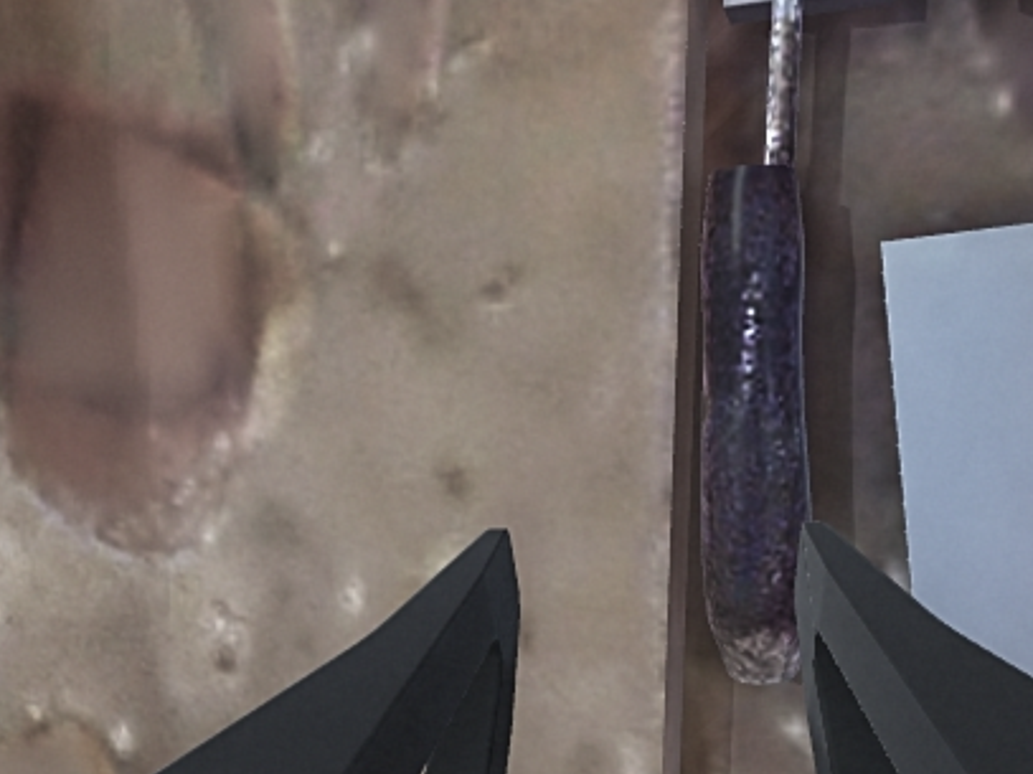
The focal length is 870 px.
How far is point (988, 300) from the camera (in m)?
0.178
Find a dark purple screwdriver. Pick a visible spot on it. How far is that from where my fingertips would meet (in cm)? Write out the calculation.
Where the fingertips would meet: pixel (655, 561), depth ≈ 11.8 cm
Dark purple screwdriver: pixel (770, 516), depth ≈ 18.3 cm
Forward = object depth - fingertip depth = 18.3 - 11.8 = 6.5 cm
Right of the fingertips ≈ 2.5 cm
Down from the fingertips ≈ -0.5 cm
Total distance = sqrt(forward^2 + right^2 + down^2) = sqrt(6.5^2 + 2.5^2 + (-0.5)^2) = 7.0 cm
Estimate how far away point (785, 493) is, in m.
0.183
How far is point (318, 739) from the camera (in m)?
0.065
